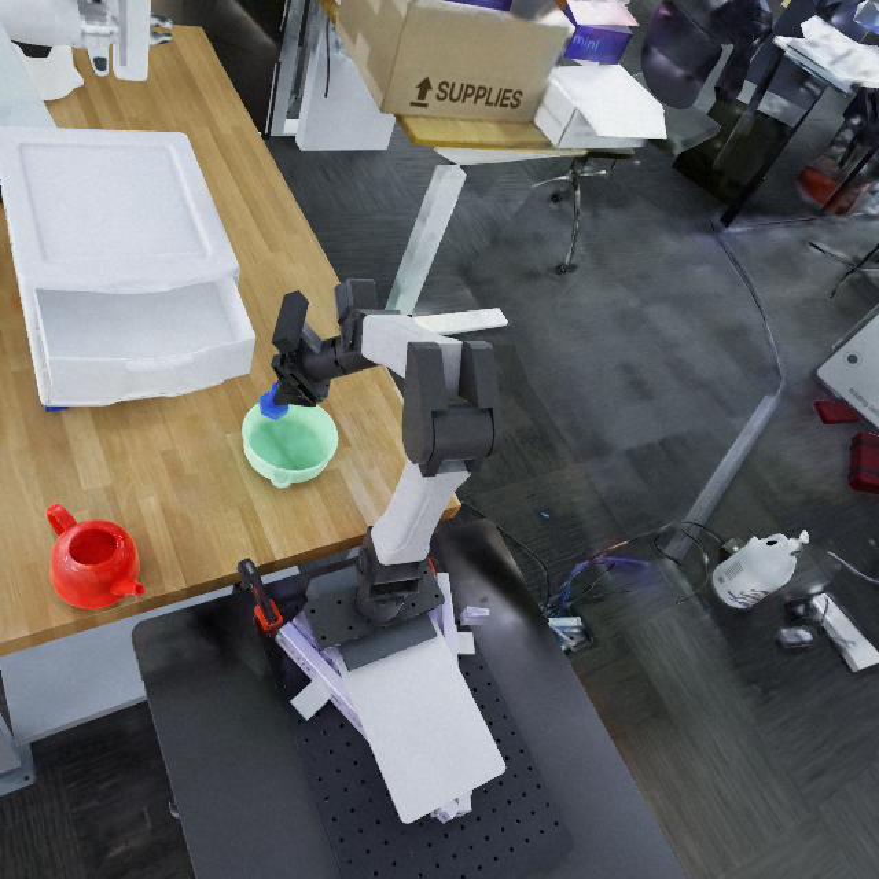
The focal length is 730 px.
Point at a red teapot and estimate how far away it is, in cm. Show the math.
Location: (100, 559)
Edge pixels: (92, 519), (99, 608)
Span in the image = sqrt((99 - 92)^2 + (608 - 519)^2) = 89 px
True span ≈ 12.0 cm
Depth = focal length * true span / span in the image = 730 * 12.0 / 89 = 98.4 cm
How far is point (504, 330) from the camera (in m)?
2.706
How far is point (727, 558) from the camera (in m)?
2.378
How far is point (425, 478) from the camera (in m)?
0.784
